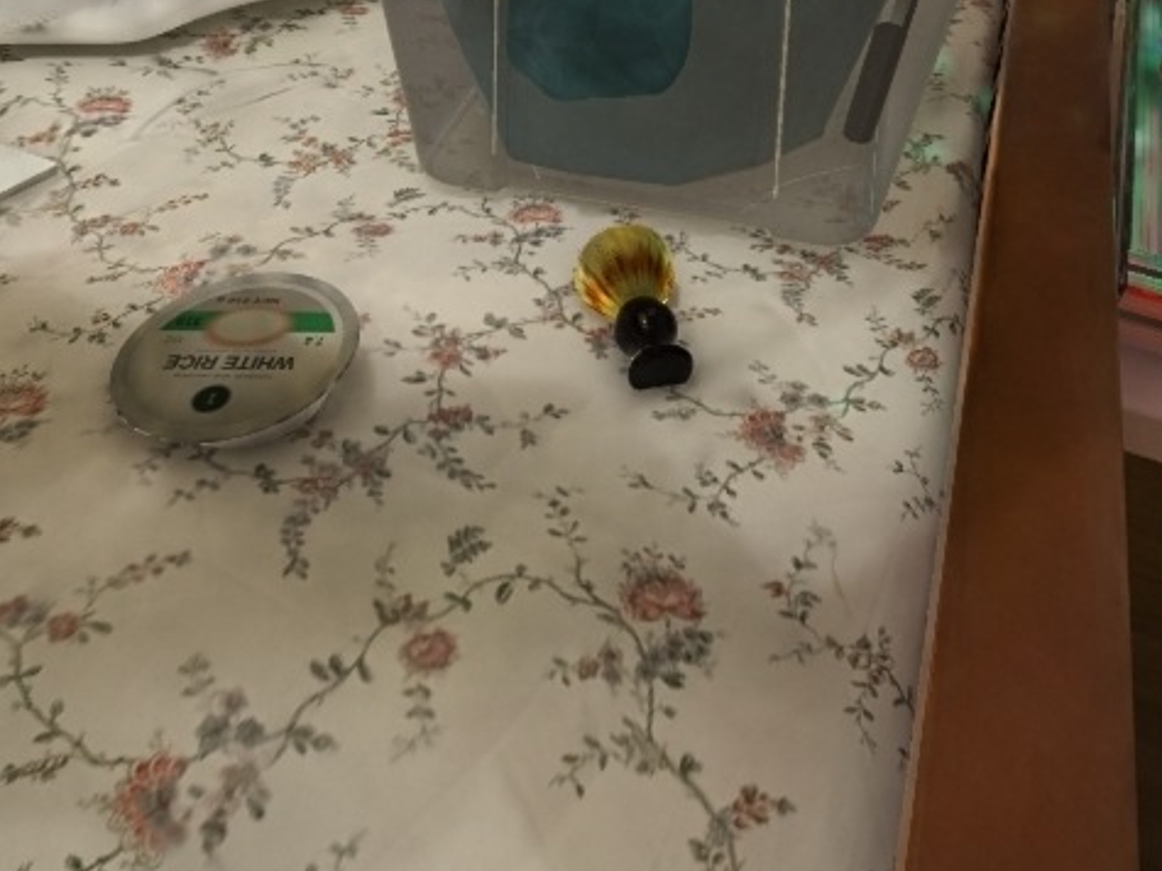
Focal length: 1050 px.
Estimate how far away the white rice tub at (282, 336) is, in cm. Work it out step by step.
Real size ≈ 12.4 cm
Edges: (115, 359), (351, 359)
Apparent size = 351 - 115 = 236 px
Distance = focal length * real size / apparent size = 1050 * 12.4 / 236 = 55.2 cm
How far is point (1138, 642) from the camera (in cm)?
139.6
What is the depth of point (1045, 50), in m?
0.689
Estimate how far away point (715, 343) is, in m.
0.613
